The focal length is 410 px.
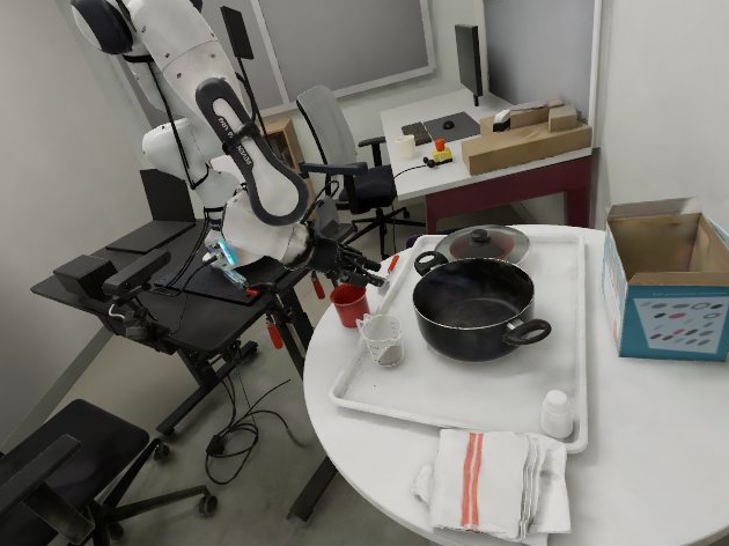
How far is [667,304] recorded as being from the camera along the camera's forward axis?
2.175ft

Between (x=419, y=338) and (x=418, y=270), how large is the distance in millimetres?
160

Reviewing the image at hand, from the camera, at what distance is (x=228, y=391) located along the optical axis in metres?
2.00

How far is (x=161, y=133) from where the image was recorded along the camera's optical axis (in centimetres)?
94.9

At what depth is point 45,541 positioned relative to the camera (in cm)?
106.8

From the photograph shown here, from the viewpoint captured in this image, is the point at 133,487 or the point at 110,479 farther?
the point at 133,487

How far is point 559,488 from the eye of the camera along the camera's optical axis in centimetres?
53.9

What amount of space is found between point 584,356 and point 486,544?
362mm

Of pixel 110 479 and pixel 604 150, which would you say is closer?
pixel 110 479

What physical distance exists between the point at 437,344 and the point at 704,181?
91.0 cm

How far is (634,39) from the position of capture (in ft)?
4.14

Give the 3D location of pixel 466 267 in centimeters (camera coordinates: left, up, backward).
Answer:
(-23.8, 1.2, -94.7)

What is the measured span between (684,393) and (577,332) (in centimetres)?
18.4

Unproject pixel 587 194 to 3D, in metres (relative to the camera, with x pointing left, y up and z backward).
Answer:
(-0.921, 0.323, -1.687)

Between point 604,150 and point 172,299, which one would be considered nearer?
point 172,299

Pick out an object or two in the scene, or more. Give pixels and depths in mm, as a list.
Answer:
- blue box (669,290): 649 mm
- black pot (450,308): 964 mm
- yellow boxy gadget (444,152): 1819 mm
- clear measuring cup (383,345): 804 mm
- black swivel chair (36,502): 967 mm
- white towel (509,474): 564 mm

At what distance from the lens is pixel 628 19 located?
1.27m

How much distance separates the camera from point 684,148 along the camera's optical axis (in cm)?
114.7
